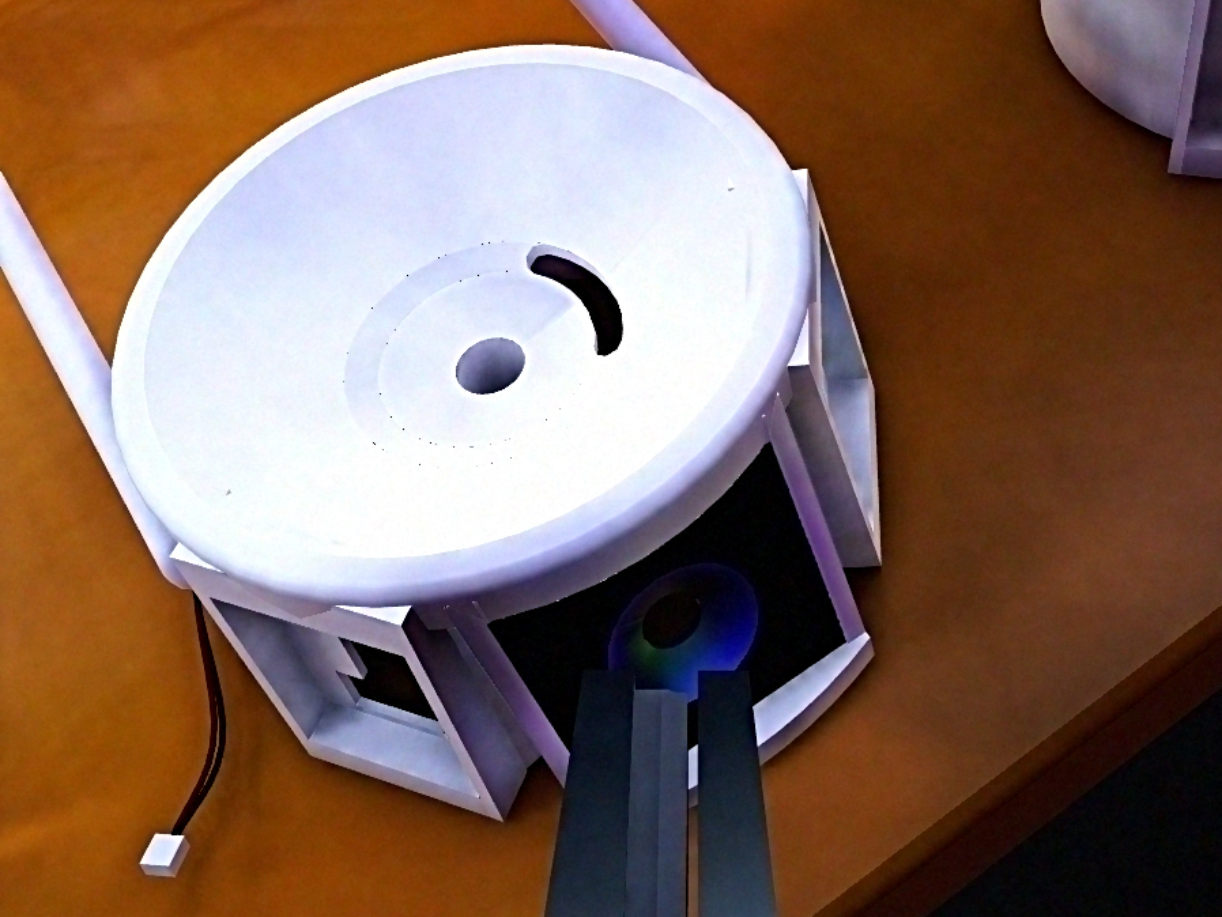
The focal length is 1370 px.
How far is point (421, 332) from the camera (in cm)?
20.2
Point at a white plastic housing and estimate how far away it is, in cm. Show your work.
Position in the image: (346, 265)
Endpoints: (129, 512), (859, 342)
Size in pixels = sqrt((859 - 129)^2 + (512 - 342)^2) = 750 px
Actual size ≈ 10.8 cm
Distance = focal length * actual size / size in pixels = 1370 * 10.8 / 750 = 19.7 cm
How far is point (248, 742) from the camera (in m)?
0.210
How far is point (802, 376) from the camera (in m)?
0.169
